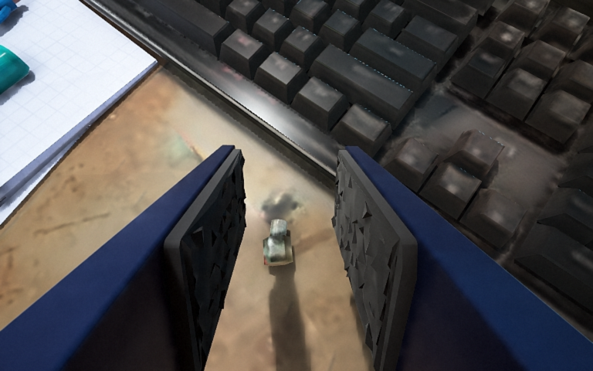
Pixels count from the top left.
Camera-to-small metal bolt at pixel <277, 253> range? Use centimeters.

Depth: 11.9 cm.

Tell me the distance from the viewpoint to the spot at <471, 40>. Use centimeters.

The camera is 15.5 cm from the spot at <471, 40>.

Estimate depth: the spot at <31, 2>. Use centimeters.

Around 18.2 cm.

